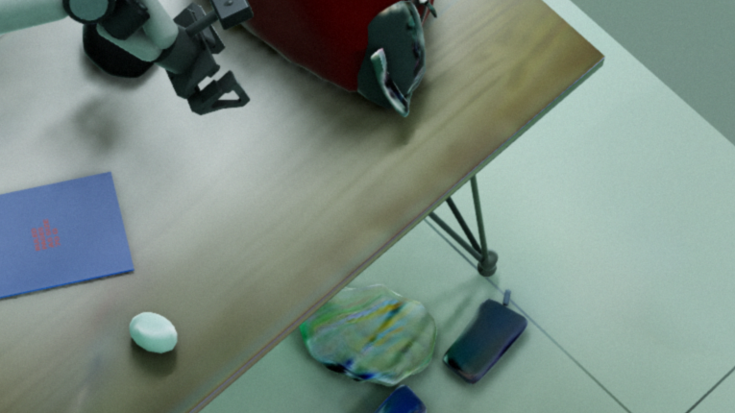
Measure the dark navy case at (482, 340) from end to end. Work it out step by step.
Actual size ~ 14.2 cm
Endpoints: (455, 374), (510, 308)
Size in pixels = sqrt((510 - 455)**2 + (374 - 308)**2) = 86 px
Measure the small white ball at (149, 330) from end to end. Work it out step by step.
Actual size ~ 6.6 cm
Endpoints: (131, 321), (175, 344)
Size in pixels = sqrt((175 - 131)**2 + (344 - 321)**2) = 50 px
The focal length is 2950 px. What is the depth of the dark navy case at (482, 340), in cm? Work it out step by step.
Depth = focal length * actual size / size in pixels = 2950 * 14.2 / 86 = 487.1 cm
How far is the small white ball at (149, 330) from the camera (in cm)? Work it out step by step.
Depth = focal length * actual size / size in pixels = 2950 * 6.6 / 50 = 389.4 cm
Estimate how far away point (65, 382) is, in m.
3.886
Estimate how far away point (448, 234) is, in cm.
482.5
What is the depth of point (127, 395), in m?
3.879
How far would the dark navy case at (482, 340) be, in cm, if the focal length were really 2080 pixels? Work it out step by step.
Depth = focal length * actual size / size in pixels = 2080 * 14.2 / 86 = 343.4 cm
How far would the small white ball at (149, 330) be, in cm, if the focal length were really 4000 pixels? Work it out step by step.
Depth = focal length * actual size / size in pixels = 4000 * 6.6 / 50 = 528.0 cm
